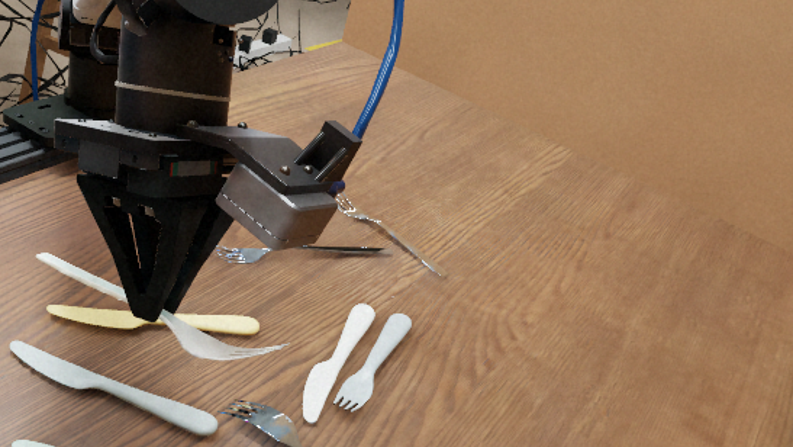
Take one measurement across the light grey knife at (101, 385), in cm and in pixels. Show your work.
True size: about 16.7 cm
Edge pixels: (13, 352), (216, 429)
Apparent size = sqrt((216 - 13)^2 + (429 - 352)^2) = 217 px
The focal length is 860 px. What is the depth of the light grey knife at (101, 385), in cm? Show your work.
Depth = focal length * true size / apparent size = 860 * 16.7 / 217 = 66.2 cm
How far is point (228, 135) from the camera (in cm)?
39.9
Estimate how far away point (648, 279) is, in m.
1.00
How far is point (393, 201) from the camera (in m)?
1.00
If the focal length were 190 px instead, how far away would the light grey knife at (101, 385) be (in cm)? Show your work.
Depth = focal length * true size / apparent size = 190 * 16.7 / 217 = 14.6 cm
